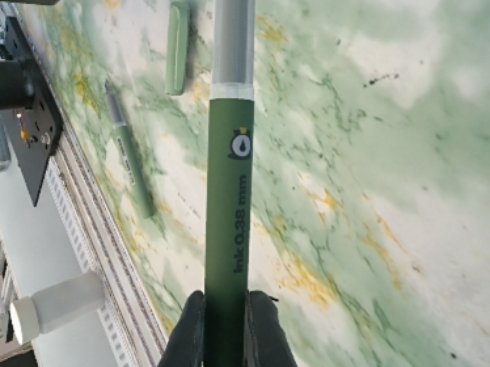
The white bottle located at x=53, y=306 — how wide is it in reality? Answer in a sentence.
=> The breadth of the white bottle located at x=53, y=306 is about 4.2 cm.
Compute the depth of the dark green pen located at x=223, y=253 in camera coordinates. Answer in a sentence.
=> The distance between the camera and the dark green pen located at x=223, y=253 comes out to 9.0 cm.
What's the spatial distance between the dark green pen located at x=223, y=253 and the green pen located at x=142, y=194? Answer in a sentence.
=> Between the dark green pen located at x=223, y=253 and the green pen located at x=142, y=194, the distance is 22.7 cm.
